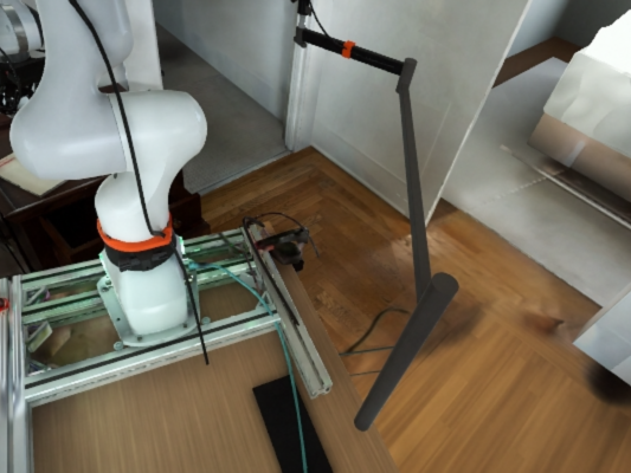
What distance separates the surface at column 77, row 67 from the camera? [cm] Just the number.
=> 55
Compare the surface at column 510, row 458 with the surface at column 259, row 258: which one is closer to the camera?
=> surface at column 259, row 258
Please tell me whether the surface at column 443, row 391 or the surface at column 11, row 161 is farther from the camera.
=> surface at column 443, row 391
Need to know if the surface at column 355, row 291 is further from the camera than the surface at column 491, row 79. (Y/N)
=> Y
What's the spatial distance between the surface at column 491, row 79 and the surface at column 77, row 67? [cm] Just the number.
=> 147
